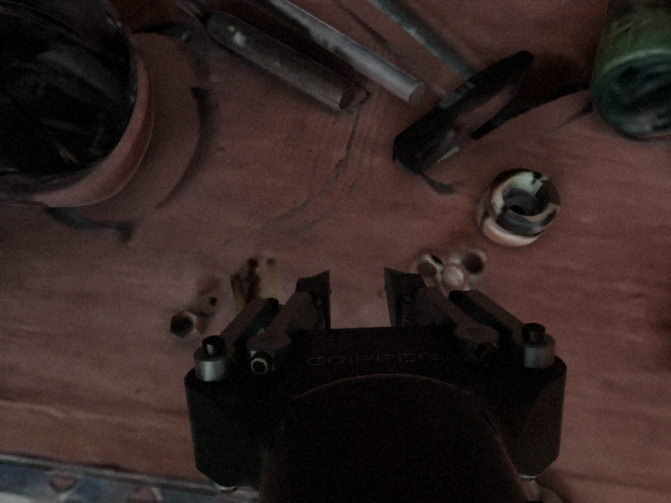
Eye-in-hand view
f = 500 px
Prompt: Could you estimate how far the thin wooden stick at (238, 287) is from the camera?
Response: It's about 26.9 centimeters away.

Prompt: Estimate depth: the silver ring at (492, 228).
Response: 27.6 centimeters.

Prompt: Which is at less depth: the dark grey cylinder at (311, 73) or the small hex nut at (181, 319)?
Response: Going with the small hex nut.

